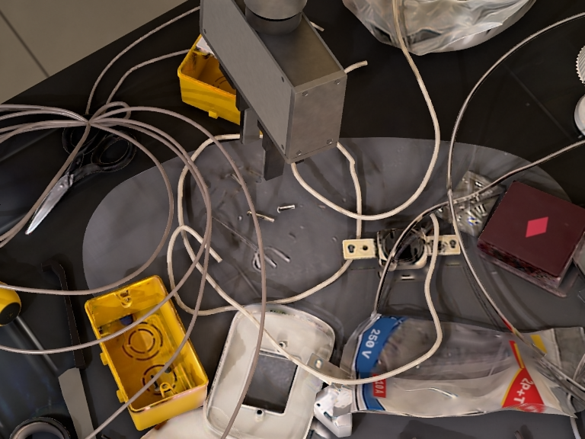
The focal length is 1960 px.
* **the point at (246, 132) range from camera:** 5.2 feet
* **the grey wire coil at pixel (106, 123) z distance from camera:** 5.4 feet
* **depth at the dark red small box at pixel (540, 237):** 5.3 feet
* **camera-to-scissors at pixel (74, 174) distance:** 5.4 feet
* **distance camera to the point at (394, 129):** 5.5 feet
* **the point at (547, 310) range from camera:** 5.2 feet
